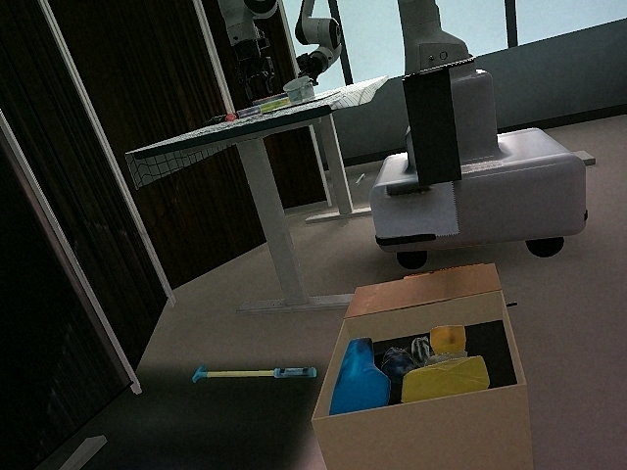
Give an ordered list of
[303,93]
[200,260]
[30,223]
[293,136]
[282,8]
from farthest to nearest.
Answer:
[293,136], [282,8], [200,260], [303,93], [30,223]

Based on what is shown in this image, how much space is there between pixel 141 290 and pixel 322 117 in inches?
51.44

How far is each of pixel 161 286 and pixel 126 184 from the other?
47.7 cm

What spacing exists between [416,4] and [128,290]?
1.380 meters

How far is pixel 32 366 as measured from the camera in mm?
1066

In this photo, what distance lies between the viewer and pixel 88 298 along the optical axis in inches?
47.13

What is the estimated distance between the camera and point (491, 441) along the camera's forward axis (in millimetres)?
756

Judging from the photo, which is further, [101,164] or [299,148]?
[299,148]

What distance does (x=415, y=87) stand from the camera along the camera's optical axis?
1.268 m

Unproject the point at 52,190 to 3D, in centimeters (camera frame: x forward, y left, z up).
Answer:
(119.4, 78.0, 13.3)

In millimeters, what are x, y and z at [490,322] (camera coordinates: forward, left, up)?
(1009, -447, -222)

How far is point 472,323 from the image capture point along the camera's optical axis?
101.9cm

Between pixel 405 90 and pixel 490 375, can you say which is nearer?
pixel 490 375

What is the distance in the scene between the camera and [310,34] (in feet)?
5.229

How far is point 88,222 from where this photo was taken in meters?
1.348

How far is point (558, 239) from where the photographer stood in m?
1.435

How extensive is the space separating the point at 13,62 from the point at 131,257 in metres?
0.754
